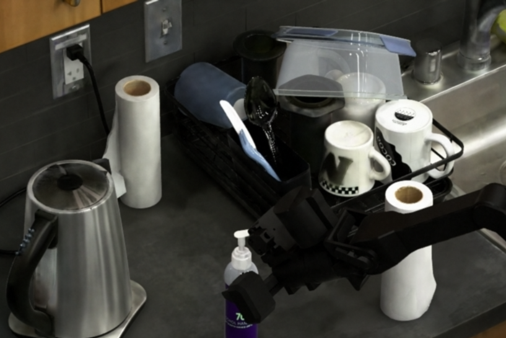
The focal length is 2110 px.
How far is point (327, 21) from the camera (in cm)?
345.1
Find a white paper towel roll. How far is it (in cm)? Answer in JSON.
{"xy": [135, 158], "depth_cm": 316.6}
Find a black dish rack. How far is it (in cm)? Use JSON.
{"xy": [191, 116], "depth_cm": 320.7}
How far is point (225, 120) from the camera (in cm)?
320.2
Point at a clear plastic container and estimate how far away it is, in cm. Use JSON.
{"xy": [322, 62], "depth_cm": 313.5}
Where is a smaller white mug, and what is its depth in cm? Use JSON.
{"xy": [351, 177], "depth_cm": 315.3}
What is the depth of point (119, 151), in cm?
317.9
